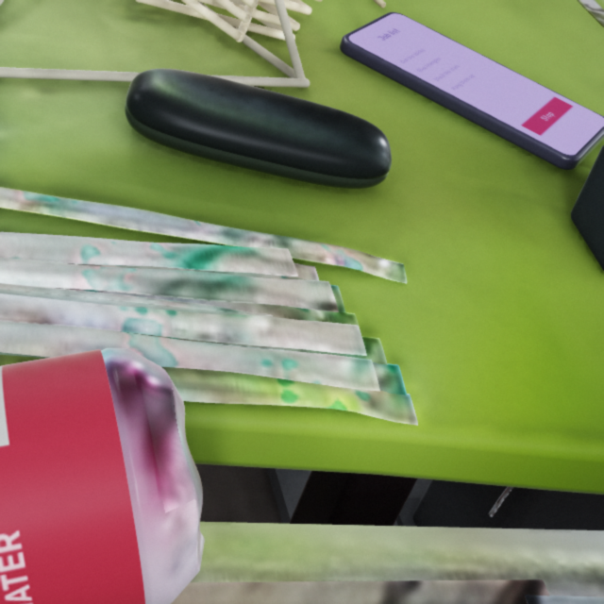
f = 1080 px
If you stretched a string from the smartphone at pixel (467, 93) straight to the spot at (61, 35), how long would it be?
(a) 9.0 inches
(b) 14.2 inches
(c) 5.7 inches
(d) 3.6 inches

(a) 9.0 inches

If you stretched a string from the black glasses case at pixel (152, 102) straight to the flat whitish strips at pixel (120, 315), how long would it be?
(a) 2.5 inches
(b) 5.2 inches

(b) 5.2 inches

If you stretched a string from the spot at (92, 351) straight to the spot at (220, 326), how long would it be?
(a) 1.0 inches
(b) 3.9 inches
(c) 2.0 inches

(b) 3.9 inches

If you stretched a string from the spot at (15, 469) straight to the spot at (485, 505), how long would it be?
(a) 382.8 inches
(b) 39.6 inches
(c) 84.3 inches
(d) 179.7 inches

(b) 39.6 inches

